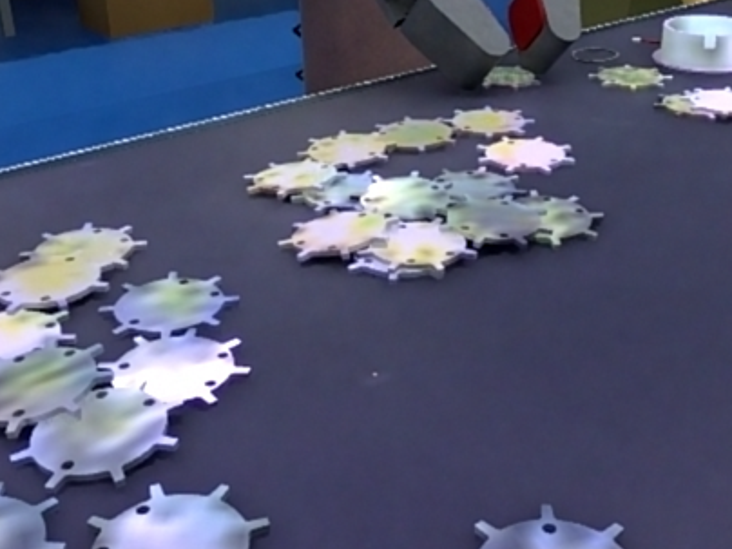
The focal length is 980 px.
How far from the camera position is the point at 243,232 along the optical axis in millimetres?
370

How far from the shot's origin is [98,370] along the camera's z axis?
28.5 centimetres

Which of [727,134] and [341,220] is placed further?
[727,134]

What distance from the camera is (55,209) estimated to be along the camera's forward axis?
1.296 ft

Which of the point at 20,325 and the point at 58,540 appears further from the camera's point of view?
the point at 20,325

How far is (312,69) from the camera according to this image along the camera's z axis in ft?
3.670

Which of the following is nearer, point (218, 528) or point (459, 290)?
point (218, 528)

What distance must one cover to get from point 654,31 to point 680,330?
38.4 cm

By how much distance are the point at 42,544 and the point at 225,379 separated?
2.84 inches

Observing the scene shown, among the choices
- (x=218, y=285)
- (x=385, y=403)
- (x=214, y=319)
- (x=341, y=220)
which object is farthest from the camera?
(x=341, y=220)

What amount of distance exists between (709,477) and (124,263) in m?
0.205

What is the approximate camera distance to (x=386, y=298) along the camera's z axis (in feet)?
1.055

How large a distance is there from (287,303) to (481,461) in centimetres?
10.0

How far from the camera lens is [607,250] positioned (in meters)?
0.348

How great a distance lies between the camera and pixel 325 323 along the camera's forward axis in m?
0.308

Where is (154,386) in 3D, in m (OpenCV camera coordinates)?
(-0.059, 0.031, 0.275)

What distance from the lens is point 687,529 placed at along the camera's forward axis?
8.72 inches

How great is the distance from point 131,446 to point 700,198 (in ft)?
0.813

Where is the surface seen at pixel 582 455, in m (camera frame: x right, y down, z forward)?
(0.054, 0.045, 0.246)

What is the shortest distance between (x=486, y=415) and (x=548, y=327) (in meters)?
0.051

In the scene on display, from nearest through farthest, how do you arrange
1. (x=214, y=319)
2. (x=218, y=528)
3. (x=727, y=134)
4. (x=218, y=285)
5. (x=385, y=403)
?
(x=218, y=528), (x=385, y=403), (x=214, y=319), (x=218, y=285), (x=727, y=134)

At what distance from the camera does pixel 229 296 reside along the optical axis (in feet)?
1.069

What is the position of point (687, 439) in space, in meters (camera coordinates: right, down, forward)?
(0.082, 0.042, 0.251)
